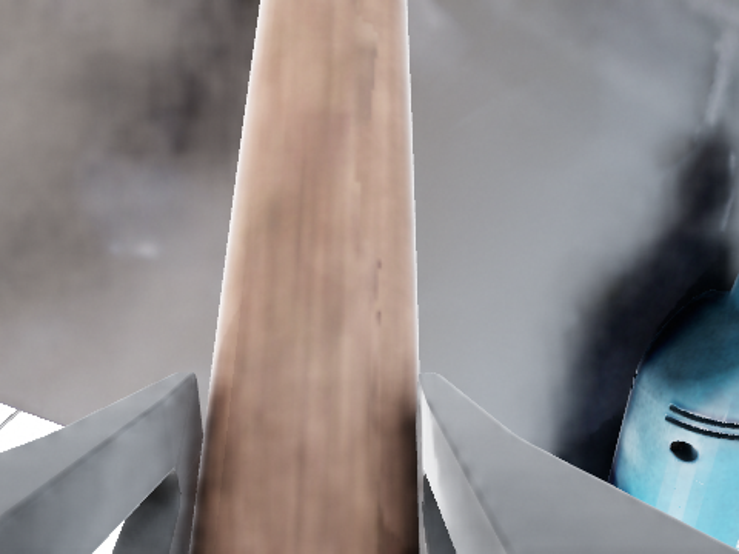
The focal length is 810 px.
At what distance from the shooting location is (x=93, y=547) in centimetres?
7.4

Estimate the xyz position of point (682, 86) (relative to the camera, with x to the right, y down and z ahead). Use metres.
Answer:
(0.122, -0.074, 0.315)

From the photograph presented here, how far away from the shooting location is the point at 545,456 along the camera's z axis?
0.072m

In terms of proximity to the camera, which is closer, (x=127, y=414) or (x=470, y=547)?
(x=470, y=547)

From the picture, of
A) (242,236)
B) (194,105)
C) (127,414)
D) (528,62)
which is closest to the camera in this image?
(127,414)

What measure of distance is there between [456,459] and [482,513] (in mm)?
12

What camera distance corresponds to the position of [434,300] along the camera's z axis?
313 millimetres

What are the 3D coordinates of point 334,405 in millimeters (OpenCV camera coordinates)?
(-5, 18, 111)

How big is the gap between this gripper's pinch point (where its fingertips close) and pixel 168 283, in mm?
182

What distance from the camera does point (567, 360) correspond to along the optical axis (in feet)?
1.100

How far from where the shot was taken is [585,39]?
0.300m

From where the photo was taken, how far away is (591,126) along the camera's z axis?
31.0 centimetres

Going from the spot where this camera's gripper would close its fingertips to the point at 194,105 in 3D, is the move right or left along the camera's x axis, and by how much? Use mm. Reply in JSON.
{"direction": "left", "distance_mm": 50}

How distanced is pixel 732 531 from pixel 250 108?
0.260m

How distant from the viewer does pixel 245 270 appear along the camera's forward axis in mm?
121

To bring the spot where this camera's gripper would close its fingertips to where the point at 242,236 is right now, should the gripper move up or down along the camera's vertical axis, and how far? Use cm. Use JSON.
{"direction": "up", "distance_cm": 2.5}

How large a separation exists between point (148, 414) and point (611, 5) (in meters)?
0.266

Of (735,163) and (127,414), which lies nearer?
(127,414)

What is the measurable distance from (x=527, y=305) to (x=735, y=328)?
0.255 ft

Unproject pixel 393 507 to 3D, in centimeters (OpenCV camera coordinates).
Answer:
(0.3, 3.0, 10.7)

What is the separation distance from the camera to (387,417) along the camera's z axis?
112mm

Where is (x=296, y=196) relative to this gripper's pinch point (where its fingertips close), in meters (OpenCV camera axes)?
(-0.003, -0.032, 0.010)

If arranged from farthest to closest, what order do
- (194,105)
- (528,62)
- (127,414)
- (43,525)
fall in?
(528,62)
(194,105)
(127,414)
(43,525)

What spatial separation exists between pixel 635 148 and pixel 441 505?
0.863 ft

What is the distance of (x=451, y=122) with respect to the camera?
0.296 meters

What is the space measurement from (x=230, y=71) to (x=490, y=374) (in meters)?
0.155
